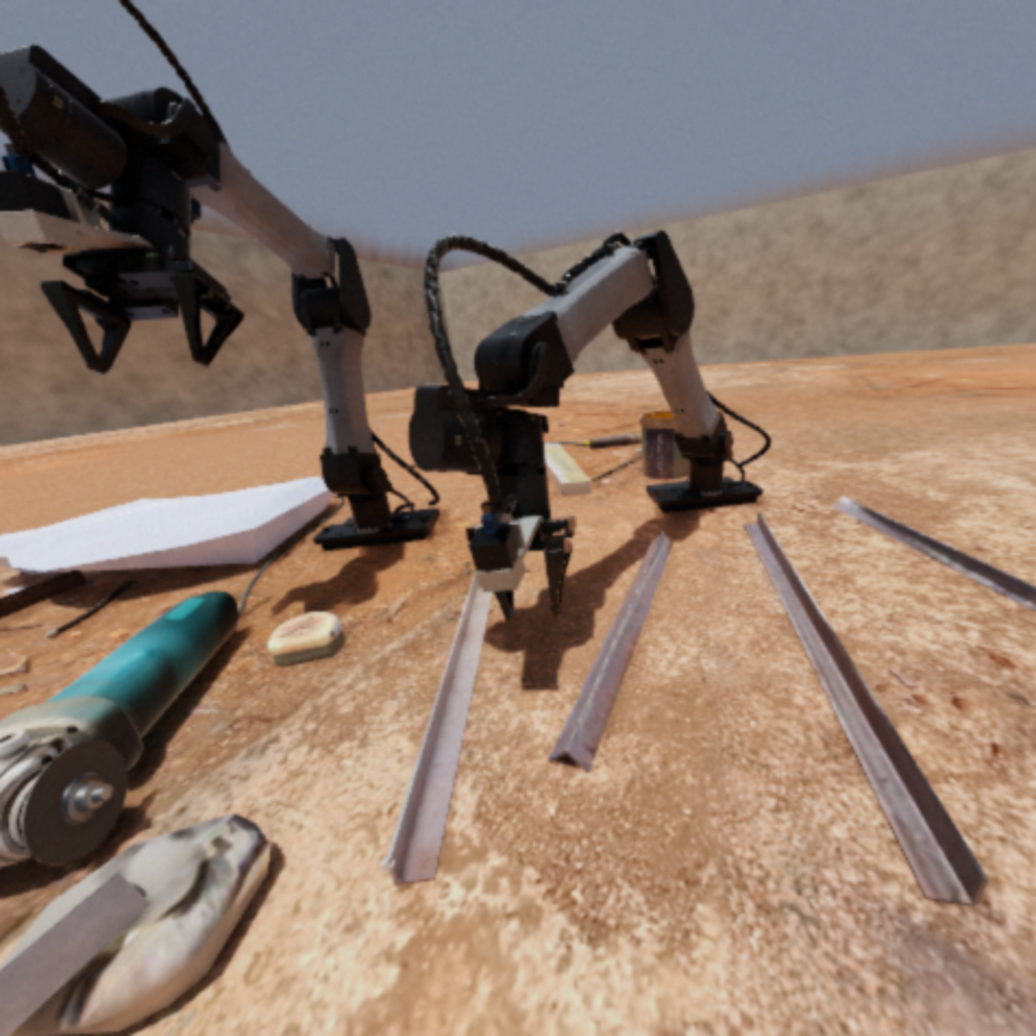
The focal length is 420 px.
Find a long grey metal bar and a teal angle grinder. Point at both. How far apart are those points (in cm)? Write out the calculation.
Long grey metal bar: pixel (64, 939), depth ≈ 19.8 cm
Teal angle grinder: pixel (20, 788), depth ≈ 26.3 cm
Difference across the image ≈ 11.2 cm
Depth difference = 26.3 - 19.8 = 6.5 cm
Distance = √(difference across the image² + depth difference²) = √(11.2² + 6.5²) = 12.9 cm
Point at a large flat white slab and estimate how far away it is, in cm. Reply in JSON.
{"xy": [218, 536], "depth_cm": 65.3}
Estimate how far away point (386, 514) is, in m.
0.75
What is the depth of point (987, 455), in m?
0.94
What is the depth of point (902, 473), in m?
0.88
